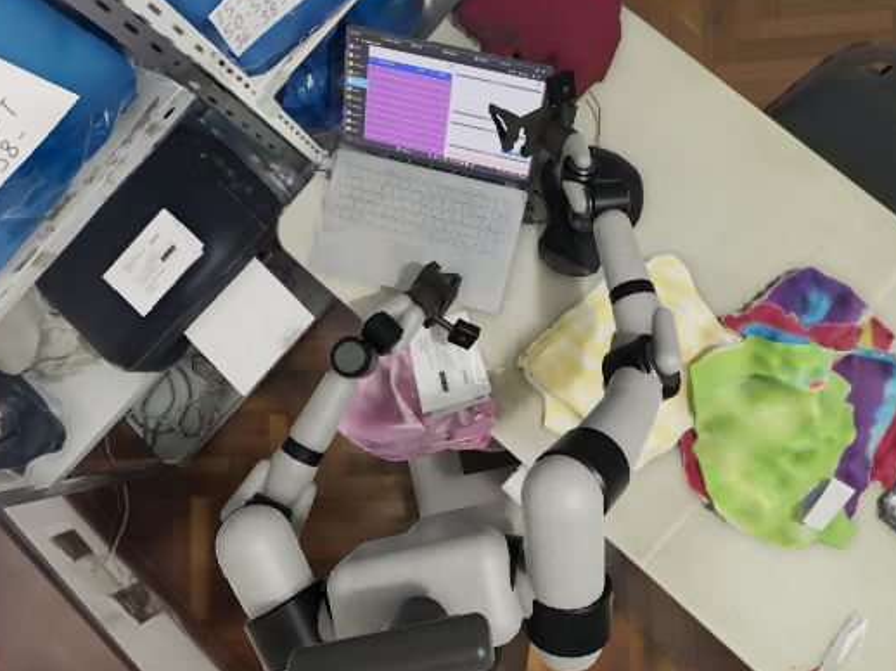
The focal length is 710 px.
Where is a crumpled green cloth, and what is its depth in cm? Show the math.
Position in the image: (777, 467)
Edge pixels: (744, 532), (806, 344)
Span in pixels = sqrt((806 - 744)**2 + (532 - 344)**2) = 198 px
True span ~ 33.1 cm
Depth = focal length * true span / span in pixels = 710 * 33.1 / 198 = 118.7 cm
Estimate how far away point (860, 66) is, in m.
1.088
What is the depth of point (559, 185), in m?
1.094
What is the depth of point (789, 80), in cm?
192.6
